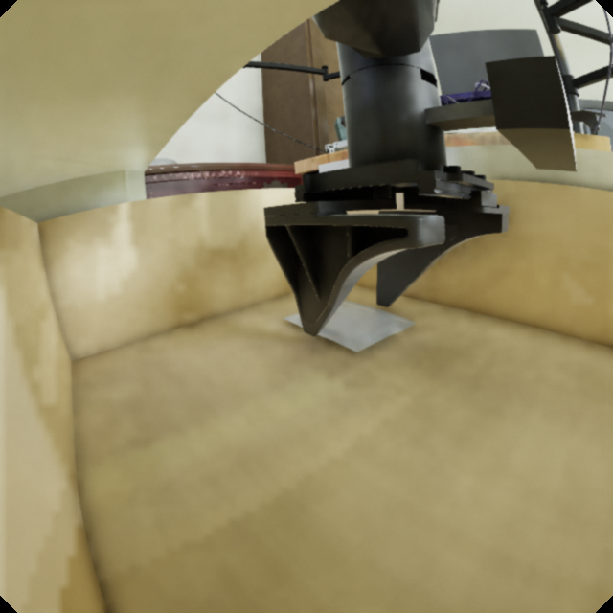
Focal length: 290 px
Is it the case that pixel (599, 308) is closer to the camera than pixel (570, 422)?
no

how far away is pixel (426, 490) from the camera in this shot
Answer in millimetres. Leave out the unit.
77

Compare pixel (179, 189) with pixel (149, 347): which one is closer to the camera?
pixel (149, 347)

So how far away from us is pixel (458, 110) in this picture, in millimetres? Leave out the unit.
100

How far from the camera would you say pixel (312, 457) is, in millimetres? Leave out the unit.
98

